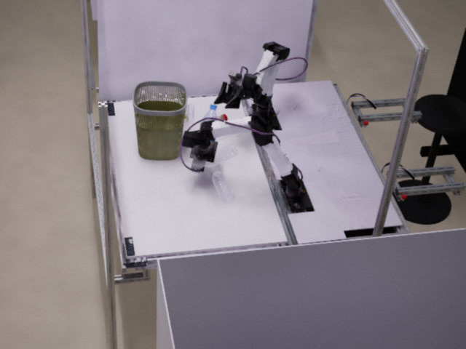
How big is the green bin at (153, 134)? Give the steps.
Actual size ≈ 38.0 cm
Edge pixels: (160, 80), (160, 160)
Size in pixels = 160 - 80 = 80 px
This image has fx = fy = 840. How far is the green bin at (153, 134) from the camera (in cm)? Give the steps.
Depth = focal length * actual size / size in pixels = 840 * 38.0 / 80 = 399.0 cm
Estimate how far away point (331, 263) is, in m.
2.383
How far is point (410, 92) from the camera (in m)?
3.160
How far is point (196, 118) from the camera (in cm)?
428.4
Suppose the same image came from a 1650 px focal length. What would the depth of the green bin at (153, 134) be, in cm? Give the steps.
Depth = focal length * actual size / size in pixels = 1650 * 38.0 / 80 = 783.8 cm
